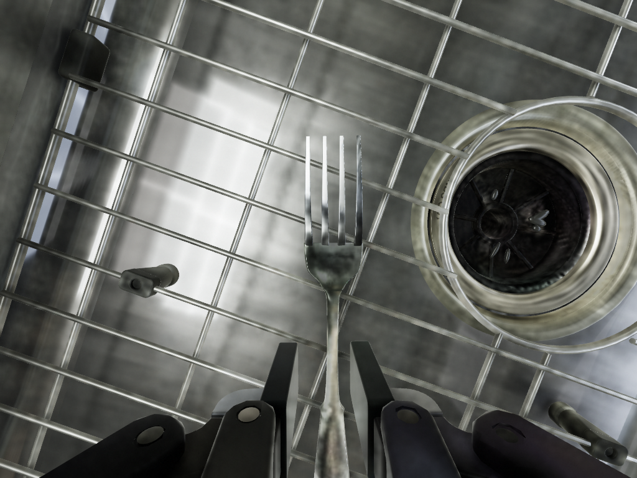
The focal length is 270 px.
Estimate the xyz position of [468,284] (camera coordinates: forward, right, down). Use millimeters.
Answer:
(166, 92, 28)

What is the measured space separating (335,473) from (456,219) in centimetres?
16.3

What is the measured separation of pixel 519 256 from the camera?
0.188 meters

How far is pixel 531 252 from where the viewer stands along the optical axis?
0.188 metres

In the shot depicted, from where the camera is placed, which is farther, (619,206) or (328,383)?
(619,206)

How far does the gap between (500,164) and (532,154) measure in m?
0.017

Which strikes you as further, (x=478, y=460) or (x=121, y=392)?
(x=121, y=392)

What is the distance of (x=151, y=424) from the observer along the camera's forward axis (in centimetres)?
5.8

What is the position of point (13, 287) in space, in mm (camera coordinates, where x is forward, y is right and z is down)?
(132, -149, 24)

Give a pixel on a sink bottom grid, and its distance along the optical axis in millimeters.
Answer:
[78, 55], 124 millimeters

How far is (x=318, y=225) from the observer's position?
125 mm

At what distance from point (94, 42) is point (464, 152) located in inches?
7.01

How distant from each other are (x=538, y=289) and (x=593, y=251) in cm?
3.8

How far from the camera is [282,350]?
0.316 feet

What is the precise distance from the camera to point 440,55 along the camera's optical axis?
4.91 inches

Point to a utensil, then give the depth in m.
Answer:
(331, 450), 0.124 m

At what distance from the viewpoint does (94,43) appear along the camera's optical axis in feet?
0.411

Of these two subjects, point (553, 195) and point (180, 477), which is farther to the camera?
point (553, 195)

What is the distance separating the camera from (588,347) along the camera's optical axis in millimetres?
131
